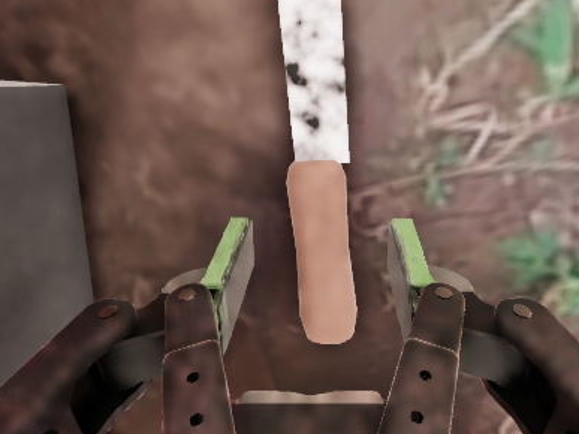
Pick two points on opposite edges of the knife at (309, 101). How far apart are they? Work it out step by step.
Actual span ≈ 2.3 cm
Opposite edges: (288, 103), (345, 99)
Apparent span = √((345 - 288)² + (103 - 99)²) = 57 px
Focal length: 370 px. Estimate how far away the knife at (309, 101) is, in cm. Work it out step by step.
Depth = focal length · actual span / apparent span = 370 · 2.3 / 57 = 14.9 cm
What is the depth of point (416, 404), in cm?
6.9
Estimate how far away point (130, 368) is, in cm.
9.7
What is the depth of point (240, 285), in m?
0.127
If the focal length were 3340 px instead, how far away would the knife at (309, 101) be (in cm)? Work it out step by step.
Depth = focal length · actual span / apparent span = 3340 · 2.3 / 57 = 134.8 cm
